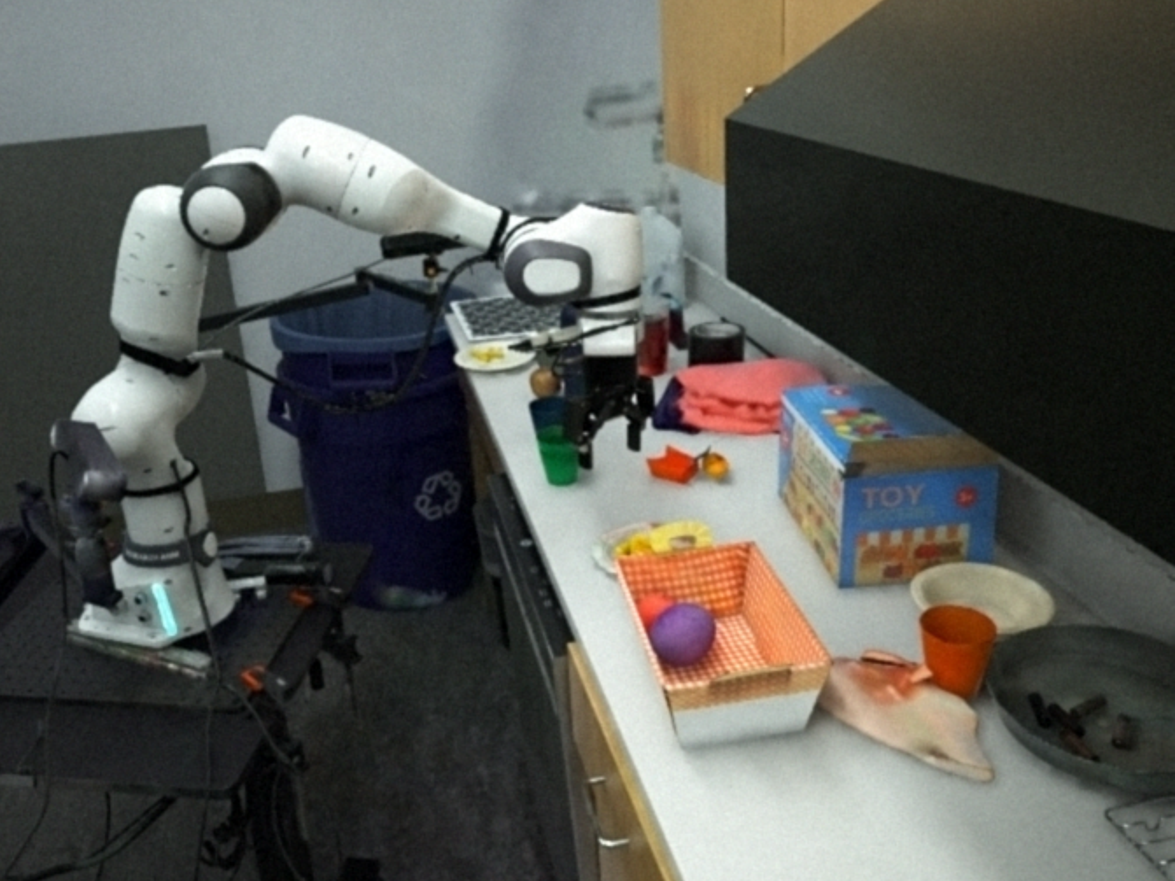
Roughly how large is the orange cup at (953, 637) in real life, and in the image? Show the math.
Real size: about 9.4 cm
Opposite edges: (938, 686), (964, 606)
Apparent size = sqrt((964 - 938)^2 + (686 - 606)^2) = 84 px
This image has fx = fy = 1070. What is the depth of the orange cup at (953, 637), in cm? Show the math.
Distance = focal length * real size / apparent size = 1070 * 9.4 / 84 = 119.7 cm
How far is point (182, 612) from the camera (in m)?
1.506
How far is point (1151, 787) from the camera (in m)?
1.003
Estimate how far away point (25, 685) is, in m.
1.497
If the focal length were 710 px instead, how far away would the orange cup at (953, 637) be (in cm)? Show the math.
Distance = focal length * real size / apparent size = 710 * 9.4 / 84 = 79.5 cm
